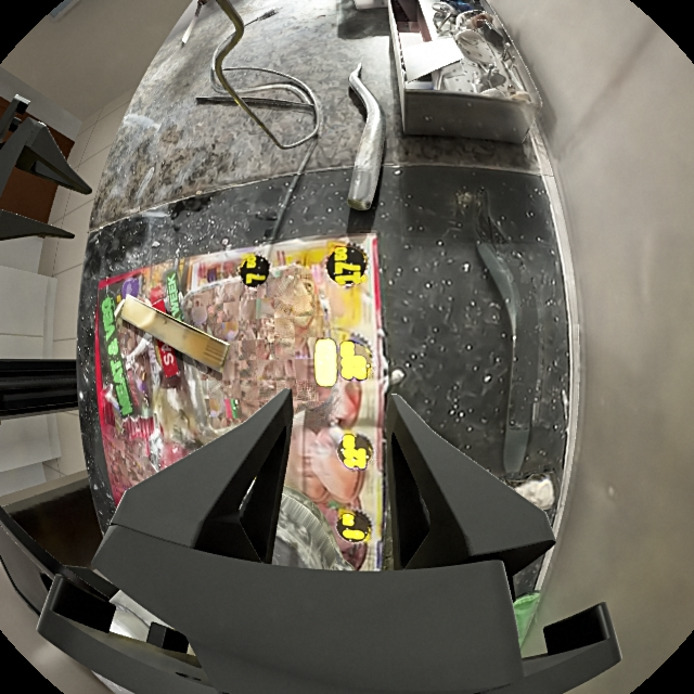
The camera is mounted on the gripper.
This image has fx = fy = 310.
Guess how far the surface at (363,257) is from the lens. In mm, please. 205
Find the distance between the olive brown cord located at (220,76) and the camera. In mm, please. 90
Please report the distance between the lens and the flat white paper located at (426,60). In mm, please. 159
